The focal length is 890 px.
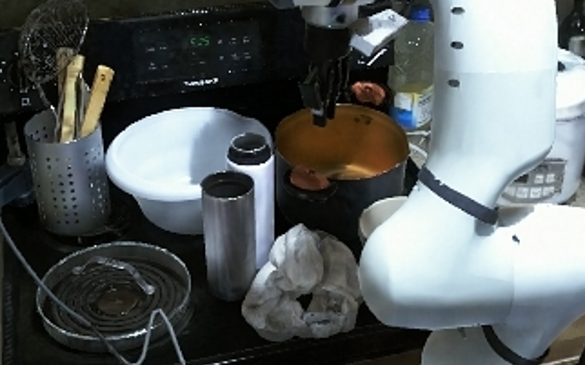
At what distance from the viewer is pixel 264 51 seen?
5.350 ft

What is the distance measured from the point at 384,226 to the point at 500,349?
173 millimetres

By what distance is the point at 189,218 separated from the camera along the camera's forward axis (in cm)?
145.6

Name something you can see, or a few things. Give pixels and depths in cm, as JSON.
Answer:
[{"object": "wooden spatula", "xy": [91, 117], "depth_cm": 140.6}, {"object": "steel tumbler", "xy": [238, 258], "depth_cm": 131.7}, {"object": "metal utensil holder", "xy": [46, 198], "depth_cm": 144.4}]

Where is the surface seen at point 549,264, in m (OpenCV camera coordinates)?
(0.235, 0.075, 0.808)

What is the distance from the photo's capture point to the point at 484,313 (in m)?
0.814

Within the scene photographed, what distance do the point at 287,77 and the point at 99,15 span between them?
0.365m

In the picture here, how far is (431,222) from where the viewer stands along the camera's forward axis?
2.616ft

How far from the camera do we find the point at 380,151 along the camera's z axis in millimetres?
1594

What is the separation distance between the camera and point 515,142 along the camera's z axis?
771mm

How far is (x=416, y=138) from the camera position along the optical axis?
1862mm

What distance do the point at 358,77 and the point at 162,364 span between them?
29.25 inches

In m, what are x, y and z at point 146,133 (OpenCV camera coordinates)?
(-0.262, -0.088, 1.589)

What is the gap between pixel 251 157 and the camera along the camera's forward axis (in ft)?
4.310
